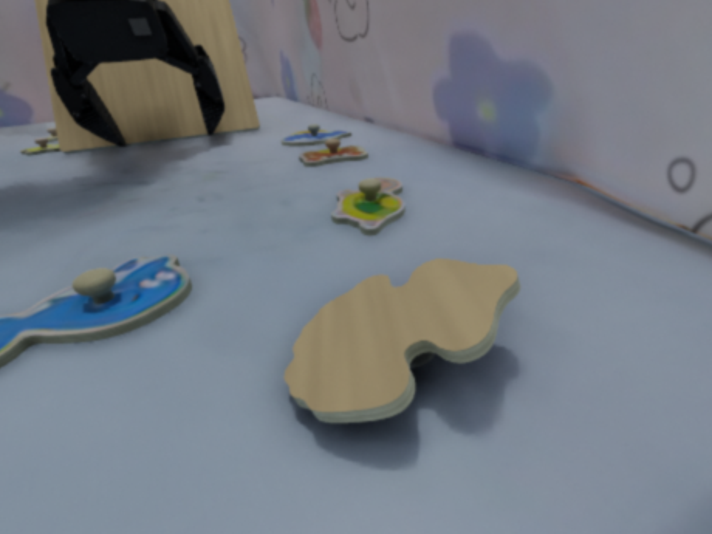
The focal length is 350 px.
Q: Less than 0.14 m from the camera: is that where the point at (431, 404) is? Return a boolean.
A: True
Q: Which lies at a shorter distance from the camera: the point at (226, 412) or the point at (585, 305)?
A: The point at (226, 412)
Q: Is distance camera to the point at (383, 183) smaller than 0.1 m? Return a boolean.
A: False
Q: Does the point at (621, 429) sit beyond the 0.04 m mark from the camera? Return a boolean.
A: True
Q: Depth of the point at (358, 150) from the viewer?
A: 0.312 m
Q: Say the depth of the point at (705, 113).
A: 0.133 m
Q: What's the spatial distance between the point at (621, 429) and the point at (226, 412)?
A: 0.094 m
